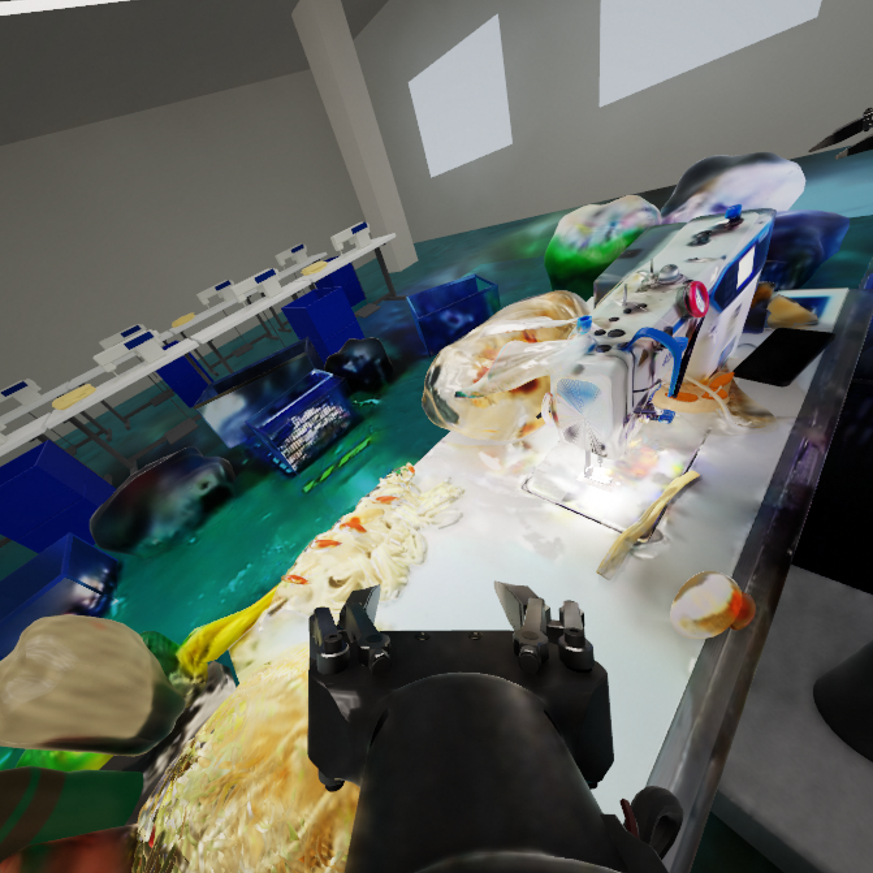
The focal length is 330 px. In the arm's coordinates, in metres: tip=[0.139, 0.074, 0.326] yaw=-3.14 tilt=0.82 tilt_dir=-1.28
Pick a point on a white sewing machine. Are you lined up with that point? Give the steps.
White sewing machine: pixel (596, 383)
Going straight down, the gripper lands at: (497, 685)
Gap right in the picture ≈ 0.187 m
Gap up in the picture ≈ 0.210 m
Picture right, in the arm's axes = (cos(yaw), sin(yaw)) = (cos(-3.14), sin(-3.14)) = (-1.000, -0.002)
Picture up, in the arm's axes = (-sin(yaw), cos(yaw)) = (0.002, -1.000)
Move = gap right × picture right + gap up × picture up = 0.187 × (-1.000, -0.002) + 0.210 × (0.002, -1.000) = (-0.187, -0.210) m
Target = tip + move = (0.139, 0.074) + (-0.187, -0.210) = (-0.048, -0.136) m
Length of the move = √((-0.187)² + (-0.210)²) = 0.281 m
Lined up (within 0.02 m)? 0.281 ≥ 0.02, so no
